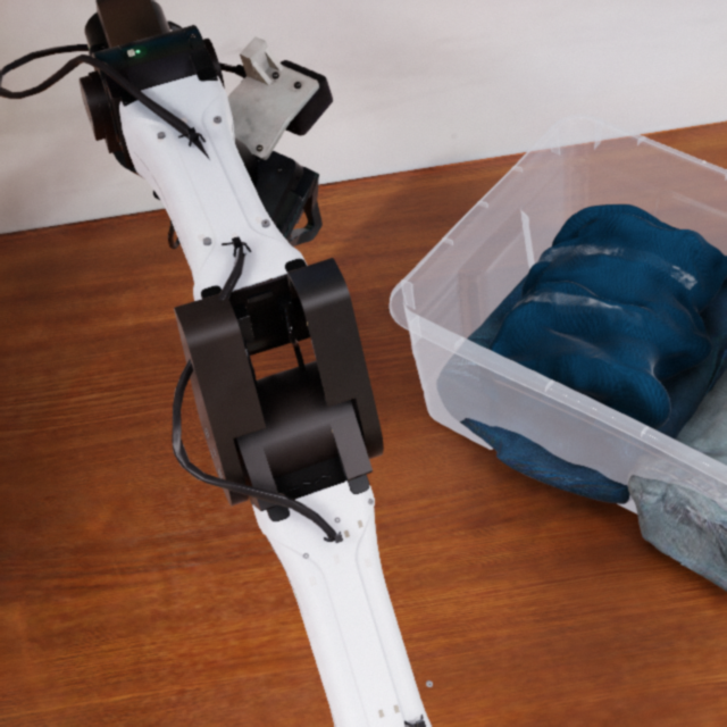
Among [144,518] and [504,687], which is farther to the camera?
[144,518]

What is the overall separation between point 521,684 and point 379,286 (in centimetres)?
41.7

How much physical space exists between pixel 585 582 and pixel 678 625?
0.08 m

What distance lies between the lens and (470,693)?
1188mm

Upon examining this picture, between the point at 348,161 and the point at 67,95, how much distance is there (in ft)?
0.88

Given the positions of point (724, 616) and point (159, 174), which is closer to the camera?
point (159, 174)

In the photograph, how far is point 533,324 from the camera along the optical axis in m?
1.27

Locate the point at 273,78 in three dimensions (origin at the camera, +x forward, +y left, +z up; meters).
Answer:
(1.181, 0.064, 0.203)

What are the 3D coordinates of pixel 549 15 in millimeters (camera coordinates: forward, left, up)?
(1454, -163, 305)

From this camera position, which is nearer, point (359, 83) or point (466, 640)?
point (466, 640)

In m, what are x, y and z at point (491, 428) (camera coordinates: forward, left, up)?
(1.302, -0.100, -0.051)

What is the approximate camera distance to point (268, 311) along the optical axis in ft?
2.95

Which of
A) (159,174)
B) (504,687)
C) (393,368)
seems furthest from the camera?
(393,368)

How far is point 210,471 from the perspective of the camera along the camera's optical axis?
134.0 cm

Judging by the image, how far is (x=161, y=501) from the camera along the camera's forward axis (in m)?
1.32

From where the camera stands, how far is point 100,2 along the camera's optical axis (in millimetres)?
1095

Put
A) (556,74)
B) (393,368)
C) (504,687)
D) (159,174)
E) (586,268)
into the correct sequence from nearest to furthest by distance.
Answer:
1. (159,174)
2. (504,687)
3. (586,268)
4. (393,368)
5. (556,74)

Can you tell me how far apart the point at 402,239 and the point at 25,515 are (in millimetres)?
424

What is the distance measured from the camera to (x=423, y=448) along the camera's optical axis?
4.396ft

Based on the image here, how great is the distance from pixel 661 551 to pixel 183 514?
37.4 cm

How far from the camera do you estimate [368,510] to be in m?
0.91

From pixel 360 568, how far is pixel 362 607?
21mm

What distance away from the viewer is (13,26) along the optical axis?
1.38 meters
